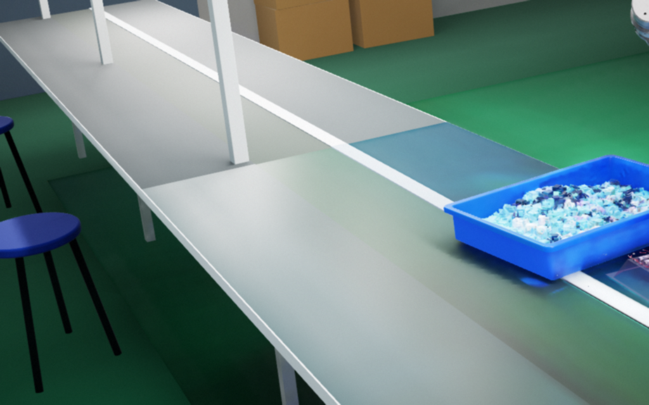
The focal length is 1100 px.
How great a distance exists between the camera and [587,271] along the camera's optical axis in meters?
1.978

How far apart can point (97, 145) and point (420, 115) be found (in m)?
0.944

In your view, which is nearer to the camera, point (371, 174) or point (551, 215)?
point (551, 215)

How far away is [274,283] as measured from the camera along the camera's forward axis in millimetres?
2078

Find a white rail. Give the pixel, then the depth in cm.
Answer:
(637,308), 181.2 cm

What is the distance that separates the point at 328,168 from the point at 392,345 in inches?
39.46

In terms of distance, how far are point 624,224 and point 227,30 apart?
1.179 meters

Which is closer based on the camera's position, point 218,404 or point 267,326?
point 267,326

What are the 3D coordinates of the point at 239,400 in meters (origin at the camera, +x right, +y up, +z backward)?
(-0.248, -0.581, -3.221)

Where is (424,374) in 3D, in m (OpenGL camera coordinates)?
(0.153, -0.264, -1.681)

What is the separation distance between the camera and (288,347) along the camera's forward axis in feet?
5.962

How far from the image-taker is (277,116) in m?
3.252

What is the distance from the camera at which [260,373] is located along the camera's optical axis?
11.046 feet

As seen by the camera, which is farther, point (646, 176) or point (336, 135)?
point (336, 135)

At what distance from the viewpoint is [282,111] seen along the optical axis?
3.292m

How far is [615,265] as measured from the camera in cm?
199.0

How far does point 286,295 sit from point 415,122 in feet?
3.734

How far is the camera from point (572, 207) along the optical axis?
2.149 meters
